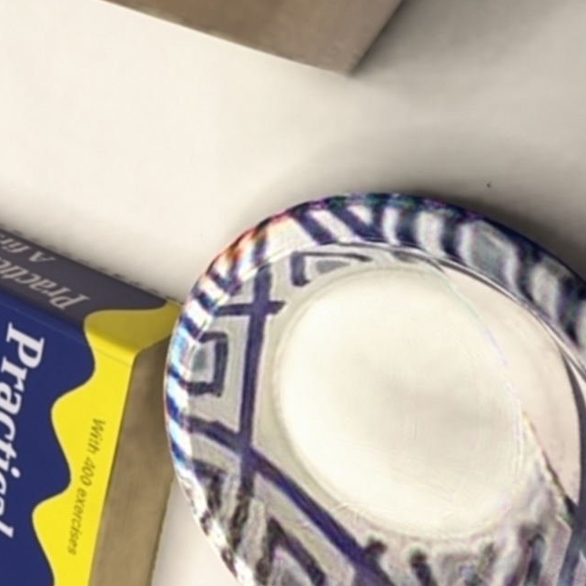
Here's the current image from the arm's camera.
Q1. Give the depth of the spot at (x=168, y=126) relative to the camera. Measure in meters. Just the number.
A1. 0.200

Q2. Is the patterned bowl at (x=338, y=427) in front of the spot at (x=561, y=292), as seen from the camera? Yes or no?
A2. no

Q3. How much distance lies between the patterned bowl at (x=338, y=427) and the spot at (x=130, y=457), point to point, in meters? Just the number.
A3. 0.076

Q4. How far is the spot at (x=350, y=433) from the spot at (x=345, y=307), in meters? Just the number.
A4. 0.047

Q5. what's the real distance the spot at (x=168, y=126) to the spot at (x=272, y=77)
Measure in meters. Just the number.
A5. 0.048

